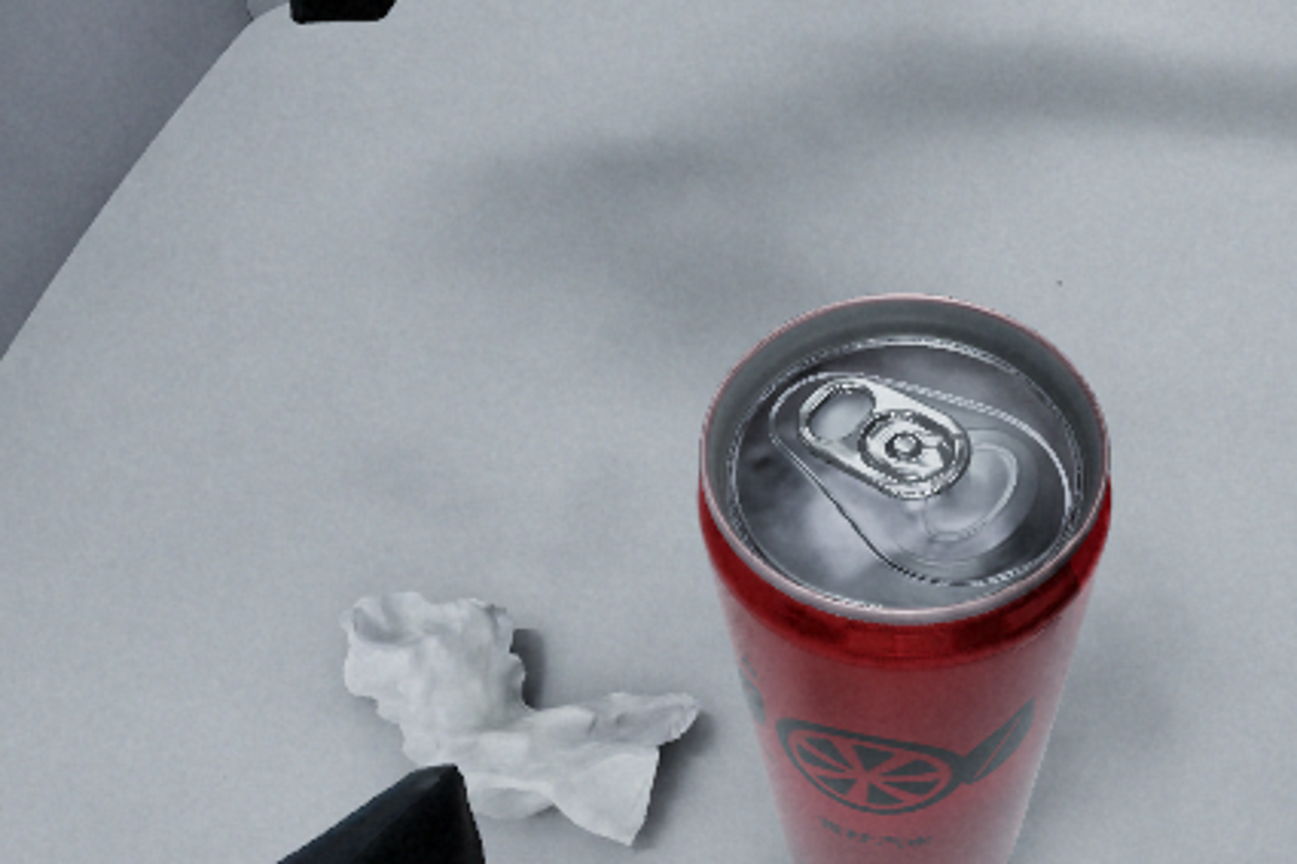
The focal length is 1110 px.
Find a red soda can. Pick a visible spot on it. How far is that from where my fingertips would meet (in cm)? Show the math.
Where the fingertips would meet: pixel (900, 831), depth ≈ 12.6 cm
Red soda can: pixel (883, 587), depth ≈ 13.6 cm
Ahead = object depth − fingertip depth = 13.6 − 12.6 = 1.0 cm
Right of the fingertips ≈ -0.1 cm
Down from the fingertips ≈ -2.8 cm
Straight-line distance = √(ahead² + right² + down²) = √(1.0² + (-0.1)² + (-2.8)²) = 3.0 cm
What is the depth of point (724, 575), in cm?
14.2
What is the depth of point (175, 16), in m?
0.477
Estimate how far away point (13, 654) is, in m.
0.309
